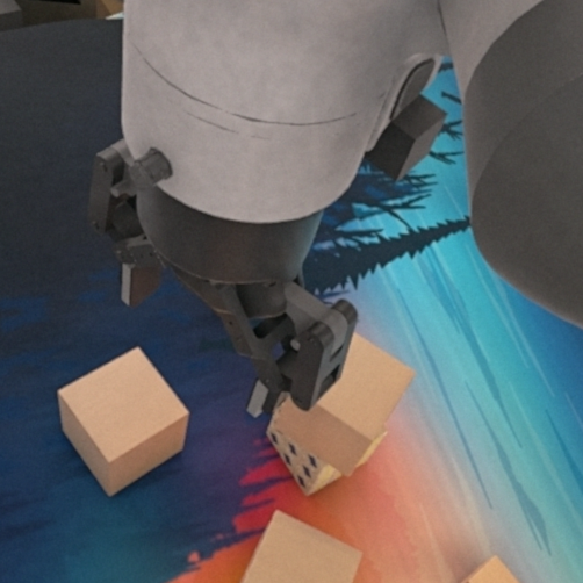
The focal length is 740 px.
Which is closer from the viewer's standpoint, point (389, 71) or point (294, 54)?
point (294, 54)

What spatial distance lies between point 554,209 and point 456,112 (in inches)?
27.83

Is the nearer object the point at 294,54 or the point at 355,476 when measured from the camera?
the point at 294,54

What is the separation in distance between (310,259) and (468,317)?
0.490 ft

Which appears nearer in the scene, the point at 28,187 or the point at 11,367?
the point at 11,367

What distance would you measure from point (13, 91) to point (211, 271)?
0.50 m

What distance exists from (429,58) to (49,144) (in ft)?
1.54

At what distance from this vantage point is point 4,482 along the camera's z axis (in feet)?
1.62

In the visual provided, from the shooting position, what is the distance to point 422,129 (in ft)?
0.98

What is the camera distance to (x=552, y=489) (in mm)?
569

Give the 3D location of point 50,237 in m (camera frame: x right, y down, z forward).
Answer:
(-0.197, -0.044, 0.613)

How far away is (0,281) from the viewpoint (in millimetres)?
581

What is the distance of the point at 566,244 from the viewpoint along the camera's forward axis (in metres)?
0.14

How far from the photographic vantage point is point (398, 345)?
61.9 cm

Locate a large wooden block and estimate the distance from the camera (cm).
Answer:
[100,408], 47.4 cm

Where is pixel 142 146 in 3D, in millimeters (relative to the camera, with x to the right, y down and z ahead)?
(-49, -47, 245)

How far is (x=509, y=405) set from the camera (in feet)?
1.99

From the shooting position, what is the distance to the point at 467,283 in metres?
0.67
